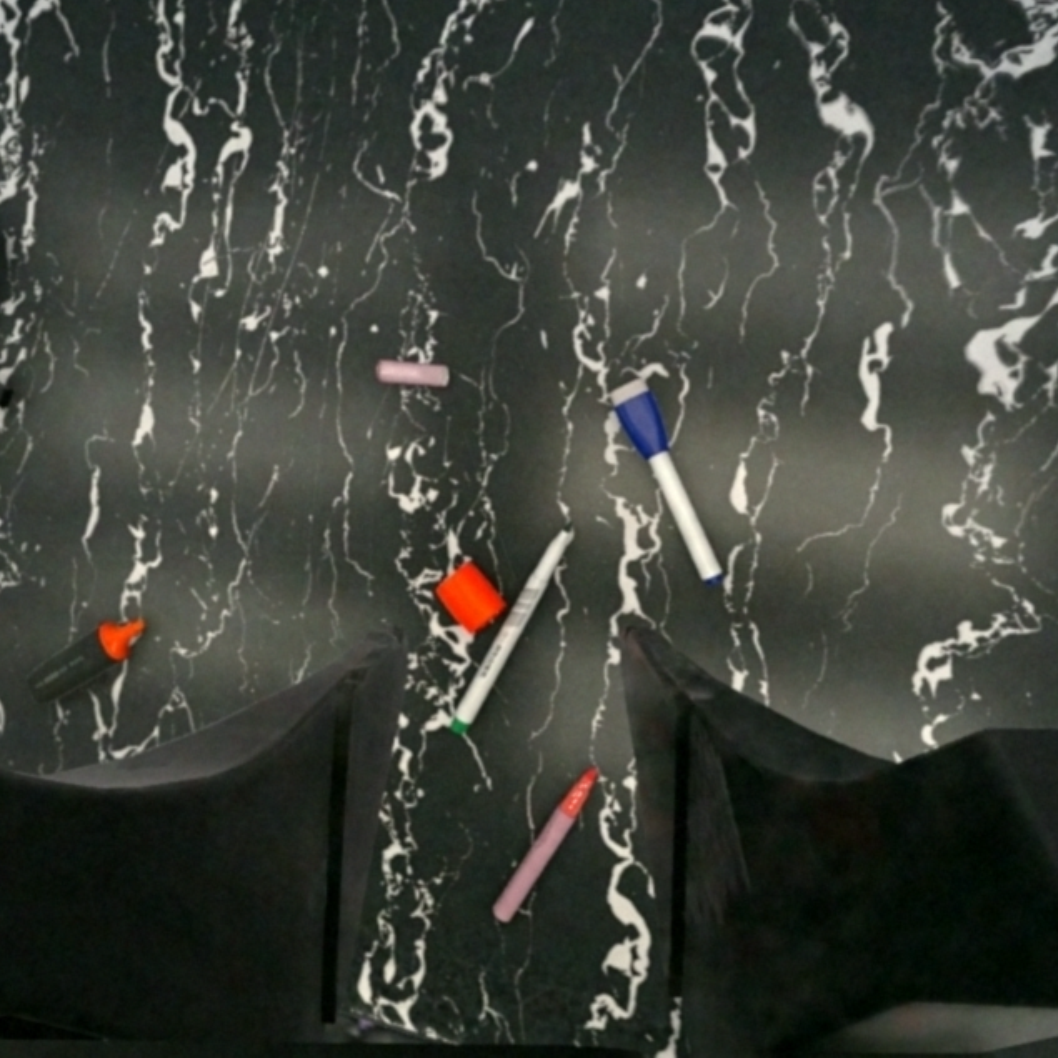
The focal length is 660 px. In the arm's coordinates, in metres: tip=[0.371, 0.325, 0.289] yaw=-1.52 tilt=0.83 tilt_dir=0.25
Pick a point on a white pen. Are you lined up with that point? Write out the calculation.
White pen: pixel (500, 655)
Spot straight below the gripper: (622, 552)
Gap right in the picture ≈ -0.065 m
Gap up in the picture ≈ -0.058 m
Picture right, in the arm's axes = (cos(yaw), sin(yaw)) = (cos(-1.52), sin(-1.52)) = (0.051, -0.999)
Picture up, in the arm's axes = (-sin(yaw), cos(yaw)) = (0.999, 0.051)
Move = gap right × picture right + gap up × picture up = -0.065 × (0.051, -0.999) + (-0.058) × (0.999, 0.051) = (-0.061, 0.062) m
New position = tip + move = (0.371, 0.325) + (-0.061, 0.062) = (0.310, 0.387) m
Length of the move = √((-0.061)² + 0.062²) = 0.087 m
Lined up (within 0.02 m)? 0.087 ≥ 0.02, so no
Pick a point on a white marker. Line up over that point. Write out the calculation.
White marker: pixel (663, 474)
Spot straight below the gripper: (622, 552)
Gap right in the picture ≈ 0.023 m
Gap up in the picture ≈ 0.042 m
Picture right, in the arm's axes = (cos(yaw), sin(yaw)) = (cos(-1.52), sin(-1.52)) = (0.051, -0.999)
Picture up, in the arm's axes = (-sin(yaw), cos(yaw)) = (0.999, 0.051)
Move = gap right × picture right + gap up × picture up = 0.023 × (0.051, -0.999) + 0.042 × (0.999, 0.051) = (0.043, -0.021) m
New position = tip + move = (0.371, 0.325) + (0.043, -0.021) = (0.414, 0.304) m
Length of the move = √(0.043² + (-0.021)²) = 0.048 m
Lined up already (within 0.02 m)? 0.048 ≥ 0.02, so no
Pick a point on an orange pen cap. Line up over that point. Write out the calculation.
Orange pen cap: pixel (484, 600)
Spot straight below the gripper: (622, 552)
Gap right in the picture ≈ -0.073 m
Gap up in the picture ≈ -0.026 m
Picture right, in the arm's axes = (cos(yaw), sin(yaw)) = (cos(-1.52), sin(-1.52)) = (0.051, -0.999)
Picture up, in the arm's axes = (-sin(yaw), cos(yaw)) = (0.999, 0.051)
Move = gap right × picture right + gap up × picture up = -0.073 × (0.051, -0.999) + (-0.026) × (0.999, 0.051) = (-0.030, 0.072) m
New position = tip + move = (0.371, 0.325) + (-0.030, 0.072) = (0.341, 0.397) m
Length of the move = √((-0.030)² + 0.072²) = 0.078 m
Lined up already (within 0.02 m)? 0.078 ≥ 0.02, so no
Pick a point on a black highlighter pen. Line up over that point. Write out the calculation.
Black highlighter pen: pixel (69, 678)
Spot straight below the gripper: (622, 552)
Gap right in the picture ≈ -0.354 m
Gap up in the picture ≈ -0.086 m
Picture right, in the arm's axes = (cos(yaw), sin(yaw)) = (cos(-1.52), sin(-1.52)) = (0.051, -0.999)
Picture up, in the arm's axes = (-sin(yaw), cos(yaw)) = (0.999, 0.051)
Move = gap right × picture right + gap up × picture up = -0.354 × (0.051, -0.999) + (-0.086) × (0.999, 0.051) = (-0.104, 0.349) m
New position = tip + move = (0.371, 0.325) + (-0.104, 0.349) = (0.267, 0.674) m
Length of the move = √((-0.104)² + 0.349²) = 0.364 m
Lined up already (within 0.02 m)? 0.364 ≥ 0.02, so no
